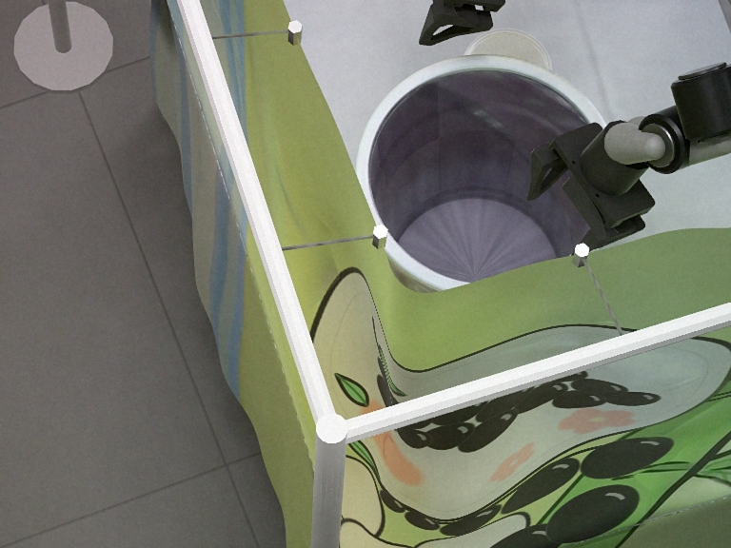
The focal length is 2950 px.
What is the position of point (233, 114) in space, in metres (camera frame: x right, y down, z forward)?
(-0.104, -0.125, 2.318)

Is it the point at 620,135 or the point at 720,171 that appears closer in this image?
the point at 620,135

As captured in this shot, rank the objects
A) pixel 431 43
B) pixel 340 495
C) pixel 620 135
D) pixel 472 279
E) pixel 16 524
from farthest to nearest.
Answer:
pixel 16 524
pixel 472 279
pixel 431 43
pixel 620 135
pixel 340 495

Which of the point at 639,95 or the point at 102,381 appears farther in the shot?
the point at 102,381

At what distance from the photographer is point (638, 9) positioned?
3.363 m

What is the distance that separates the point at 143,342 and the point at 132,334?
0.018 metres

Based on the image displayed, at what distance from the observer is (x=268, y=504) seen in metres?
3.907

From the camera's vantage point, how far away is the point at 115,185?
4.068 m

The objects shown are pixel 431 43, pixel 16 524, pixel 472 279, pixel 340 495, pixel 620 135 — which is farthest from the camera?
pixel 16 524

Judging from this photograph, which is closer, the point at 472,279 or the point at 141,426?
the point at 472,279

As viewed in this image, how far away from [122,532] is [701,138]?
4.703 feet

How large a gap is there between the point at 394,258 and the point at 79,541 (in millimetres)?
1105

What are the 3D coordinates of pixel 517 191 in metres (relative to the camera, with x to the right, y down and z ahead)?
(0.166, -0.090, 3.219)

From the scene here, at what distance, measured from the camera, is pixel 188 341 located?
13.083ft

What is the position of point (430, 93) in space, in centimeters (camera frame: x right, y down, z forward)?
(6.7, -18.5, 302.4)

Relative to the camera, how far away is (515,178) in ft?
10.493

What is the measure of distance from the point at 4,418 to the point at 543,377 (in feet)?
5.926

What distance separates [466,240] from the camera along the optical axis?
3241 millimetres

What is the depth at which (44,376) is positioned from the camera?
156.04 inches

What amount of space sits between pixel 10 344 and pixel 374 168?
3.605ft

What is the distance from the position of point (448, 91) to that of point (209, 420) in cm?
103.0

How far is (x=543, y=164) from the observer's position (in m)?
2.834

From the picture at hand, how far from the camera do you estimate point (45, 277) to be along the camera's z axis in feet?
13.173
